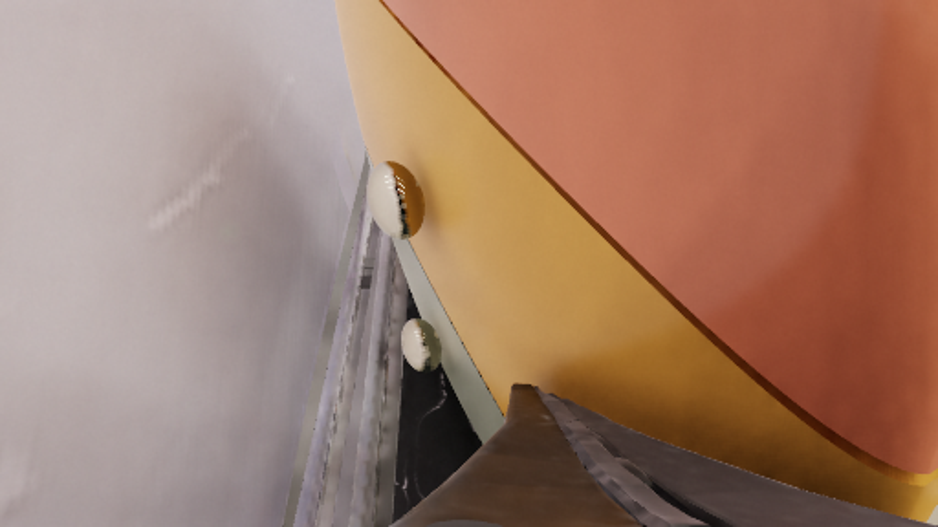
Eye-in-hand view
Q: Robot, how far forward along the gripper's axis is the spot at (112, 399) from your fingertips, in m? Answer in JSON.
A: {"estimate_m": 0.028}
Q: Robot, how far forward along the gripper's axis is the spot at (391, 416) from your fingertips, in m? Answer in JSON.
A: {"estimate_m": 0.098}
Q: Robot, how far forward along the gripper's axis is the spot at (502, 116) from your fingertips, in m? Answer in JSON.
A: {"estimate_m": 0.014}
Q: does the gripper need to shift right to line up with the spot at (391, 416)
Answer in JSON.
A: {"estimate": false}
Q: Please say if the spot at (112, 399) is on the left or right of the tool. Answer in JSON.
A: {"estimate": "left"}
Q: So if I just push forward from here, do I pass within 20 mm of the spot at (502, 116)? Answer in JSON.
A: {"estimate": false}
